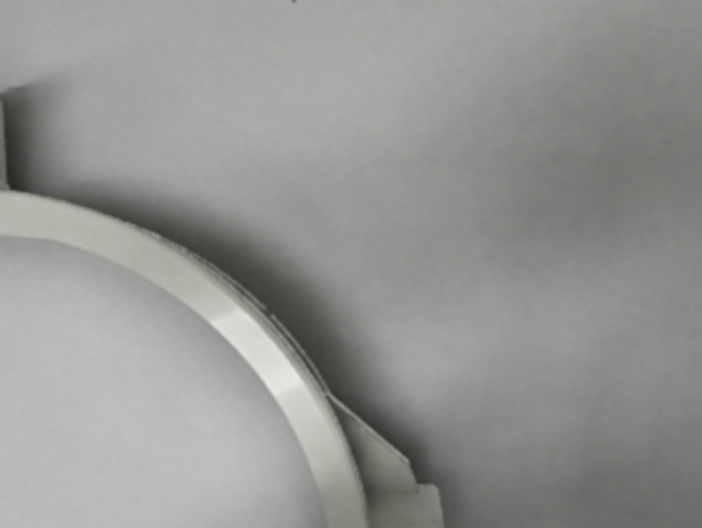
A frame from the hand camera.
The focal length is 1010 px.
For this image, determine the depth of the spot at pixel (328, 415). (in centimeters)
It's 14 cm away.
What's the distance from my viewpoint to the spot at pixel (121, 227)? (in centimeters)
About 14 cm from the camera.
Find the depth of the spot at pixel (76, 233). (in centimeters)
Estimated at 14 cm.
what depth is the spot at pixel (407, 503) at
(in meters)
Its depth is about 0.15 m.
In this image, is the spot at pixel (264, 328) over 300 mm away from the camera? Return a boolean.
False
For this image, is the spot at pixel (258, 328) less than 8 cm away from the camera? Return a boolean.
False
